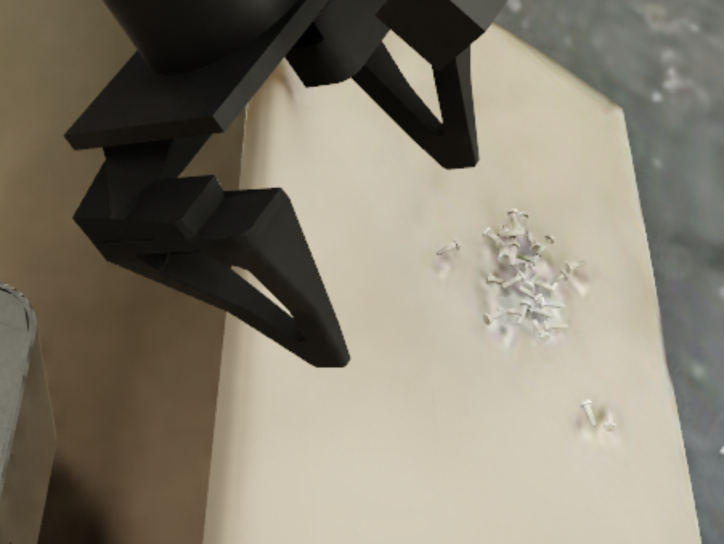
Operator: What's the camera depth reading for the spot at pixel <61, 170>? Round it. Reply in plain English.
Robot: From where the picture was taken, the spot at pixel <61, 170> is about 1.91 m away.
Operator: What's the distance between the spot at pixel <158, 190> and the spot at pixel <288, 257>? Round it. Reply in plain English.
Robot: The spot at pixel <158, 190> and the spot at pixel <288, 257> are 0.05 m apart.
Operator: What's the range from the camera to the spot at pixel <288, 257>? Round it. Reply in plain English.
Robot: The image puts the spot at pixel <288, 257> at a depth of 0.50 m.
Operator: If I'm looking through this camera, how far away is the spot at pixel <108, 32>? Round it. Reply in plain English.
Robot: The distance between the lens and the spot at pixel <108, 32> is 2.03 m.
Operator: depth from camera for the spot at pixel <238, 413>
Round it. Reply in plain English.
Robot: The camera is separated from the spot at pixel <238, 413> by 0.68 m.
